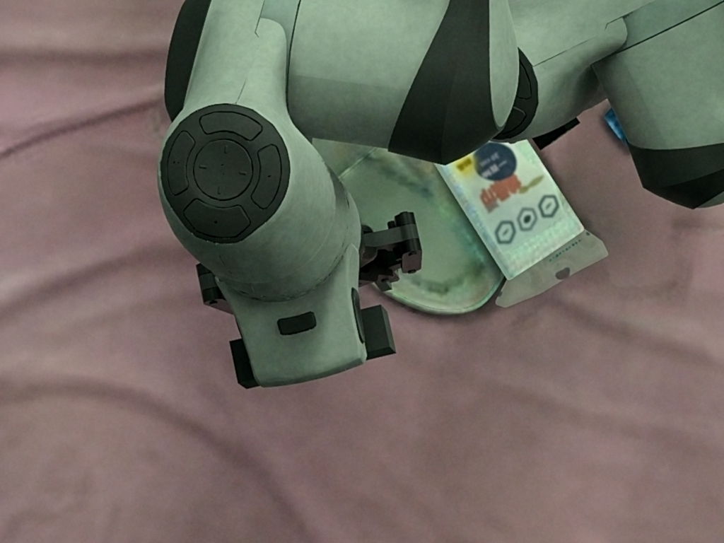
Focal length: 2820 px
Q1. If I drew a straight line from point (677, 171) to the white box at (529, 198), how long would it be? Round it.
A1. The straight-line distance between point (677, 171) and the white box at (529, 198) is 0.4 meters.

Q2. Is the white box at (529, 198) less than 3.6 meters away from where the picture was taken?
A2. Yes

Q3. Is point (266, 487) or point (361, 135) the nearer one?
A3. The nearer to the camera, of point (266, 487) and point (361, 135), is point (361, 135).

Q4. Is point (499, 314) further back in the scene than point (677, 171)?
A4. Yes

Q5. Does point (187, 281) sit beyond the 1 meter mark from the camera?
A5. Yes

Q6. Please give distance of point (499, 314) from point (37, 178). Round it.
A6. Going straight from point (499, 314) to point (37, 178) covers 0.3 meters.

Q7. How far is point (603, 238) from where the picture was taken? Round it.
A7. From the lens, point (603, 238) is about 2.1 meters away.

Q8. is the camera less than 3 meters away from point (37, 178)
A8. Yes

